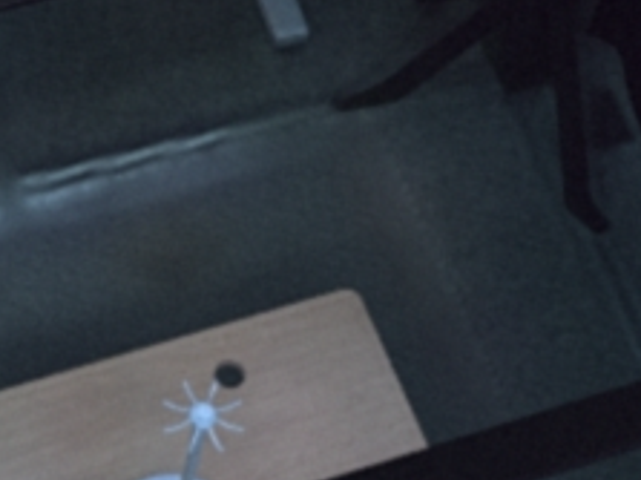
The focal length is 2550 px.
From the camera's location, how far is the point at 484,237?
4.880 metres

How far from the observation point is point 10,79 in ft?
16.143

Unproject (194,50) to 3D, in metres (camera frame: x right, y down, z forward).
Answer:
(-0.248, -0.372, 5.007)

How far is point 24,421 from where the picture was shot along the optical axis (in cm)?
390.8

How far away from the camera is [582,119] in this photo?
4846 mm

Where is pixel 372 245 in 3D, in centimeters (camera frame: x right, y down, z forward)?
(9.8, 1.1, 483.9)

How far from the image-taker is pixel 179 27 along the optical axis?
5.030 metres

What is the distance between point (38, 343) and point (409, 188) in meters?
0.791

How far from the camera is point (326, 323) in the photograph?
13.321 ft

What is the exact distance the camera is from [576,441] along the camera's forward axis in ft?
8.246

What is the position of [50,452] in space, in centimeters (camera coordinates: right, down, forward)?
(-41.4, 32.6, 388.7)

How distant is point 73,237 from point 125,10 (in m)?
0.528

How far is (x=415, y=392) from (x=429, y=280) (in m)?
0.240

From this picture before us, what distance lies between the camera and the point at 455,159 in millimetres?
4959

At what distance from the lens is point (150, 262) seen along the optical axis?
4759mm

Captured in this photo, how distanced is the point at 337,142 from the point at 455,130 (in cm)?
23.6
